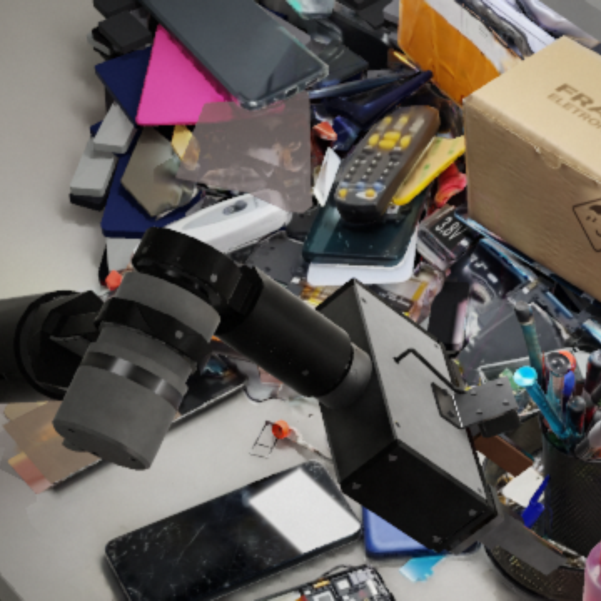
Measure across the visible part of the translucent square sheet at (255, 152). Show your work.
True span ≈ 9.3 cm
Edges: (184, 154), (310, 151)
Span in pixels = √((310 − 184)² + (154 − 151)²) = 126 px
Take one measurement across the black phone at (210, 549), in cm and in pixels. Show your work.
True span ≈ 15.9 cm
Edges: (122, 584), (343, 497)
Span in pixels = √((343 − 122)² + (584 − 497)²) = 238 px
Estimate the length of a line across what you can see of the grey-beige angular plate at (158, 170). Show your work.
True span ≈ 4.8 cm
Edges: (131, 195), (176, 156)
Span in pixels = √((176 − 131)² + (195 − 156)²) = 60 px
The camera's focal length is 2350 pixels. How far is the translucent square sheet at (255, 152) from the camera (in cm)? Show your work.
Distance from the camera = focal length × true span ÷ span in pixels = 2350 × 9.3 ÷ 126 = 173.5 cm
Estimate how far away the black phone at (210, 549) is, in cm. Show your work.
Distance from the camera = focal length × true span ÷ span in pixels = 2350 × 15.9 ÷ 238 = 157.0 cm
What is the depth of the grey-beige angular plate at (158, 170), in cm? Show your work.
Distance from the camera = focal length × true span ÷ span in pixels = 2350 × 4.8 ÷ 60 = 188.0 cm
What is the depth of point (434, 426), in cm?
131.7
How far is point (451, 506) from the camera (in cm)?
129.9
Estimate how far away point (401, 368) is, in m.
1.332
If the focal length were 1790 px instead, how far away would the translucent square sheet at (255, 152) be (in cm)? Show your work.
Distance from the camera = focal length × true span ÷ span in pixels = 1790 × 9.3 ÷ 126 = 132.1 cm
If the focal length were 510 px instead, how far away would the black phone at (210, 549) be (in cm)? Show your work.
Distance from the camera = focal length × true span ÷ span in pixels = 510 × 15.9 ÷ 238 = 34.1 cm
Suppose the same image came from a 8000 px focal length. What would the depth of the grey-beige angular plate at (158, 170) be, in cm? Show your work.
Distance from the camera = focal length × true span ÷ span in pixels = 8000 × 4.8 ÷ 60 = 640.0 cm
